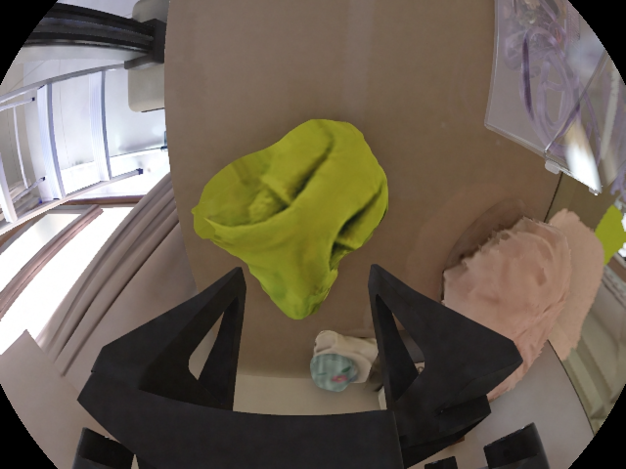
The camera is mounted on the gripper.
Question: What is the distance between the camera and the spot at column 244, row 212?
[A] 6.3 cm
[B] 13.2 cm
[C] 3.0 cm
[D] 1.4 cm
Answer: [B]

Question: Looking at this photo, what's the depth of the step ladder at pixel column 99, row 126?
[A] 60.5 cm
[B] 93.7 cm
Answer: [A]

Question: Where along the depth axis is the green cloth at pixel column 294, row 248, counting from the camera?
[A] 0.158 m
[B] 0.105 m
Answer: [A]

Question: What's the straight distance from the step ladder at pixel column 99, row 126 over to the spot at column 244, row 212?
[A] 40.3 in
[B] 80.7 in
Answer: [A]

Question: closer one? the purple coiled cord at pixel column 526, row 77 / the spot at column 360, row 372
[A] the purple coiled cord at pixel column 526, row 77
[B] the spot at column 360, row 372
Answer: [A]

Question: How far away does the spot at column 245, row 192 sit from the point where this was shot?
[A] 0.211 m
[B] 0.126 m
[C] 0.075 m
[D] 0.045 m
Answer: [B]

